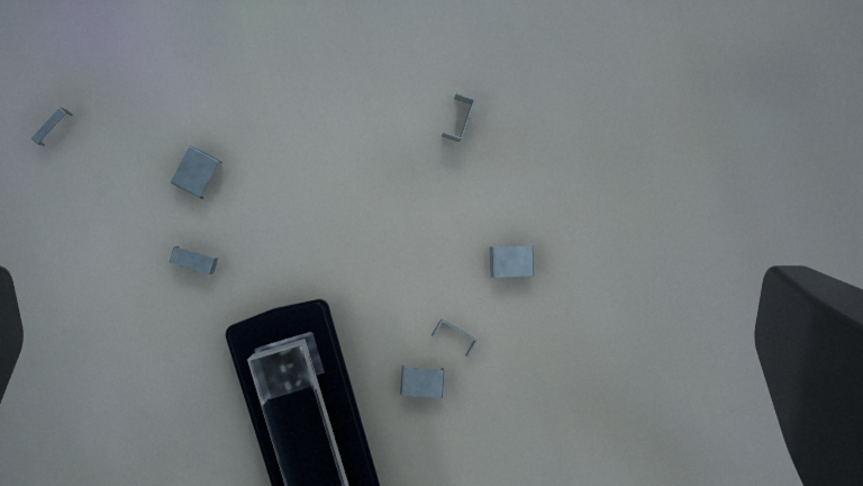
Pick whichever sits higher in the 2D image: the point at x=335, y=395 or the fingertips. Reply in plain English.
In the 2D image, the fingertips appear higher than the point at x=335, y=395.
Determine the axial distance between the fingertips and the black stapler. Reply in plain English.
Around 12.8 cm forward.
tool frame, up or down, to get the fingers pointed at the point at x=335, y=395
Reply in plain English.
To aim directly at the point at x=335, y=395, the end effector must shift, in its own frame, down.
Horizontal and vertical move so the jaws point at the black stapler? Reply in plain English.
3.0 cm to the left and 9.8 cm down, roughly.
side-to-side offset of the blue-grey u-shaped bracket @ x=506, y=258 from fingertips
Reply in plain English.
Should be 2.8 cm to the right.
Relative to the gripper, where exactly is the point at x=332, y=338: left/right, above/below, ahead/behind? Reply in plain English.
To get to the point at x=332, y=338: 2.5 cm to the left, 9.1 cm down and 14.7 cm forward.
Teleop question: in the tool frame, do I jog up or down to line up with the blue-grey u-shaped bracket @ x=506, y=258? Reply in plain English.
To aim directly at the blue-grey u-shaped bracket @ x=506, y=258, the end effector must shift, in its own frame, down.
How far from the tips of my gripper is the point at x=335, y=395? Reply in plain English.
Roughly 17.8 cm.
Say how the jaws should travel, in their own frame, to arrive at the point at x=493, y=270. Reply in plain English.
Measured from the fingertips in gripper coordinates, the point at x=493, y=270 lies 2.4 cm to the right, 7.5 cm down and 16.0 cm forward.
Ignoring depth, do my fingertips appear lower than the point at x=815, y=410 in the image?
No.
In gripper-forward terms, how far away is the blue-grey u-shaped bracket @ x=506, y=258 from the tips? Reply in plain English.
About 16.2 cm along the axis.
